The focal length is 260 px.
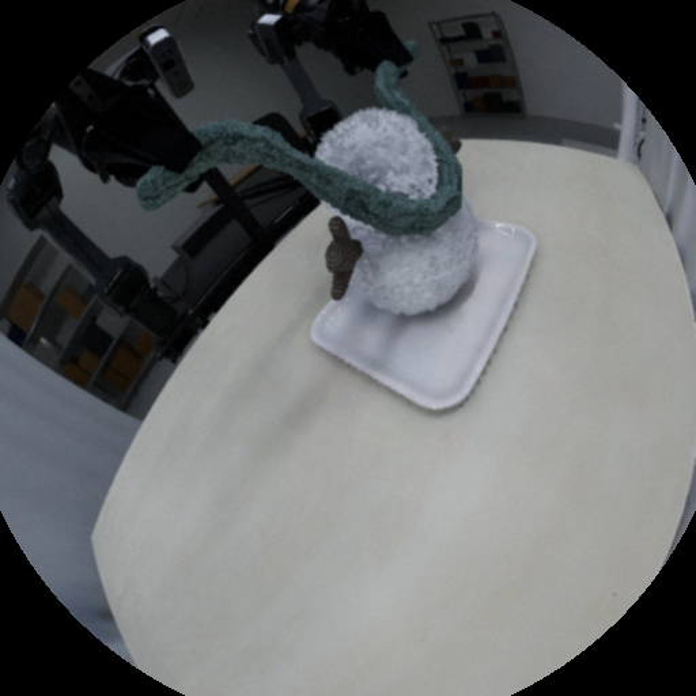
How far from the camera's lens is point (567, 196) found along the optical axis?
10.58 inches

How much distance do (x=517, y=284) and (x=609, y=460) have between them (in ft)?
0.61

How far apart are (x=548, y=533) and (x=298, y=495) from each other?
0.21 m

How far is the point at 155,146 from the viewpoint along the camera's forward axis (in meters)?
0.09

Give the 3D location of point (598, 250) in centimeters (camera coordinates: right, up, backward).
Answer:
(31.0, 12.0, -20.6)

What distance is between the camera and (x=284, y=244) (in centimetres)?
50.9

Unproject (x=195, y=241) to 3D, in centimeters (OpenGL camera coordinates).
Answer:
(-53.8, 37.5, -77.1)

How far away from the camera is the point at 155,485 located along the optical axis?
0.30 metres

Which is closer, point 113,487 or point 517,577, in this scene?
point 517,577

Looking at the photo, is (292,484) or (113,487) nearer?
(292,484)

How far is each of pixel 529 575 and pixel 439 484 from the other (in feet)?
0.36

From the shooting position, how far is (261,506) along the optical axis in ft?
0.73

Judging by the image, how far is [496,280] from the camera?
0.25 metres

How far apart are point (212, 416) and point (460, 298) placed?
343 mm

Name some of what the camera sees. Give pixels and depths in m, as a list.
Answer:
- green scarf [393,215]: 0.158 m

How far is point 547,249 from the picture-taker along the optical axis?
0.794 feet

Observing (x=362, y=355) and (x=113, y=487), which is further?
(x=113, y=487)

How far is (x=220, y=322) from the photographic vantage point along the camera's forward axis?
44.6 cm
